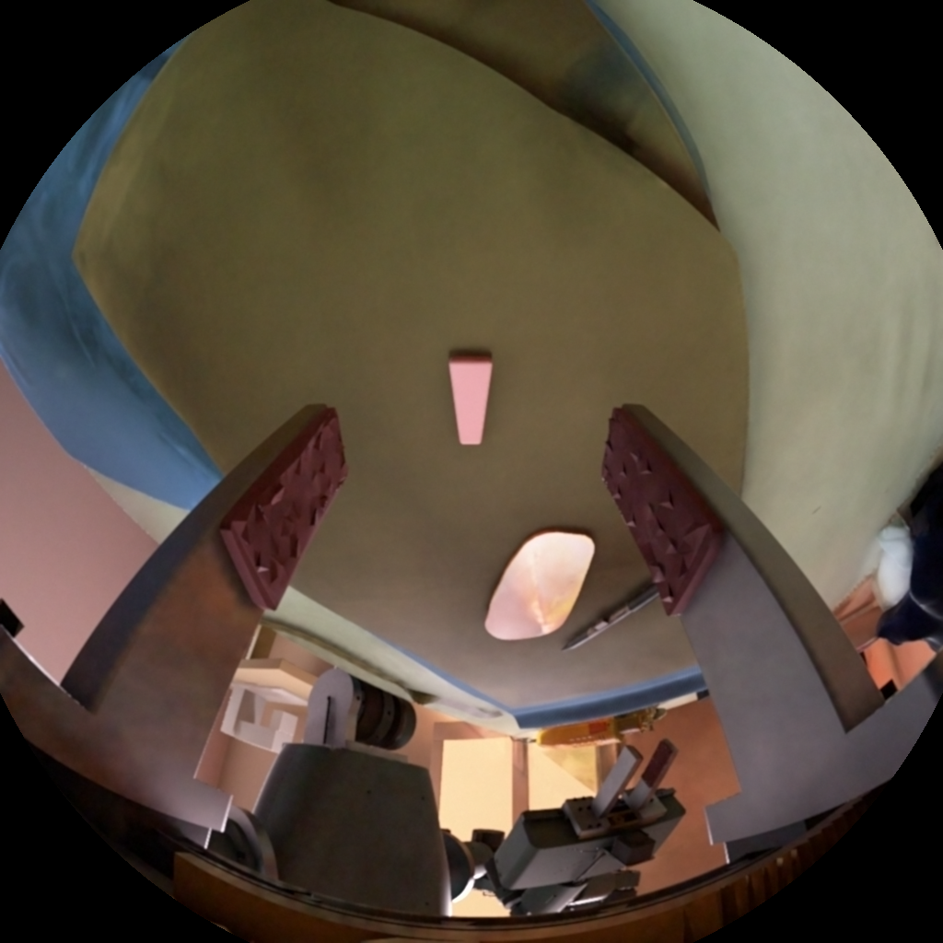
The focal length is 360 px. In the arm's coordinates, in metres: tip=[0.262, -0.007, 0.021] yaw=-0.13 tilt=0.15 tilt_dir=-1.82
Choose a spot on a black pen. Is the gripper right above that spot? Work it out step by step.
Black pen: at (647, 594)
Where the gripper would land: (478, 355)
Gap right in the image ≈ 0.114 m
Gap up in the image ≈ -0.157 m
Image right, in the arm's axes = (cos(yaw), sin(yaw)) = (cos(-0.13), sin(-0.13)) = (0.992, -0.130)
Image up, in the arm's axes = (-sin(yaw), cos(yaw)) = (0.130, 0.992)
Move = gap right × image right + gap up × image up = 0.114 × (0.992, -0.130) + (-0.157) × (0.130, 0.992) = (0.093, -0.171) m
Target = tip + move = (0.262, -0.007) + (0.093, -0.171) = (0.355, -0.178) m
Distance to move = √(0.093² + (-0.171)²) = 0.195 m
Lined up (within 0.02 m)? 0.195 ≥ 0.02, so no
